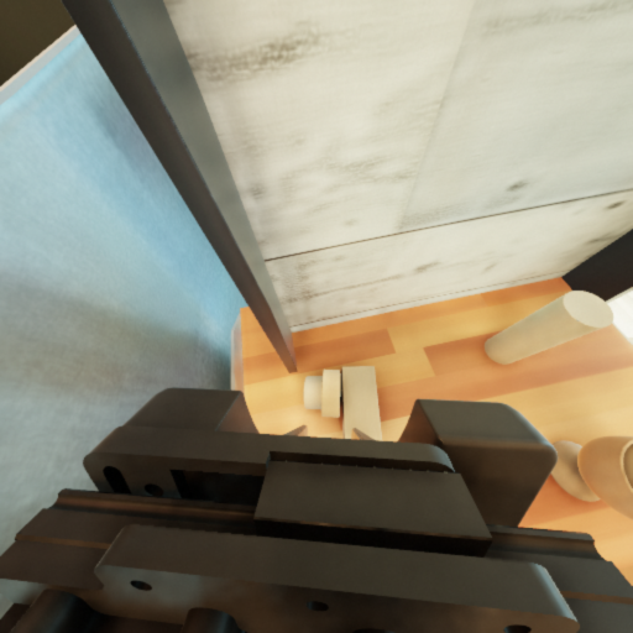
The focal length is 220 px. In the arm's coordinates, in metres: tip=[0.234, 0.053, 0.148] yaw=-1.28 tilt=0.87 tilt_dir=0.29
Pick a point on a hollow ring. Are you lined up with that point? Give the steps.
Hollow ring: at (334, 377)
Spot straight below the gripper: (330, 431)
Error right in the image ≈ 0.003 m
Error up in the image ≈ 0.042 m
Image right, in the arm's axes = (cos(yaw), sin(yaw)) = (cos(-1.28), sin(-1.28)) = (0.287, -0.958)
Image up, in the arm's axes = (-sin(yaw), cos(yaw)) = (0.958, 0.287)
Move = error right · image right + error up · image up = 0.003 · (0.287, -0.958) + 0.042 · (0.958, 0.287) = (0.041, 0.009) m
New position = tip + move = (0.234, 0.053) + (0.041, 0.009) = (0.275, 0.062) m
Length of the move = √(0.041² + 0.009²) = 0.042 m
Lined up (within 0.02 m)? 0.042 ≥ 0.02, so no
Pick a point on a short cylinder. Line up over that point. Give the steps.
Short cylinder: at (309, 390)
Spot straight below the gripper: (330, 431)
Error right in the image ≈ -0.018 m
Error up in the image ≈ 0.031 m
Image right, in the arm's axes = (cos(yaw), sin(yaw)) = (cos(-1.28), sin(-1.28)) = (0.287, -0.958)
Image up, in the arm's axes = (-sin(yaw), cos(yaw)) = (0.958, 0.287)
Move = error right · image right + error up · image up = -0.018 · (0.287, -0.958) + 0.031 · (0.958, 0.287) = (0.025, 0.026) m
New position = tip + move = (0.234, 0.053) + (0.025, 0.026) = (0.259, 0.079) m
Length of the move = √(0.025² + 0.026²) = 0.036 m
Lined up already (within 0.02 m)? 0.036 ≥ 0.02, so no
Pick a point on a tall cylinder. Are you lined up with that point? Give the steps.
Tall cylinder: at (554, 331)
Spot straight below the gripper: (330, 431)
Error right in the image ≈ 0.162 m
Error up in the image ≈ 0.073 m
Image right, in the arm's axes = (cos(yaw), sin(yaw)) = (cos(-1.28), sin(-1.28)) = (0.287, -0.958)
Image up, in the arm's axes = (-sin(yaw), cos(yaw)) = (0.958, 0.287)
Move = error right · image right + error up · image up = 0.162 · (0.287, -0.958) + 0.073 · (0.958, 0.287) = (0.116, -0.134) m
New position = tip + move = (0.234, 0.053) + (0.116, -0.134) = (0.350, -0.081) m
Length of the move = √(0.116² + (-0.134)²) = 0.177 m
Lined up (within 0.02 m)? 0.177 ≥ 0.02, so no
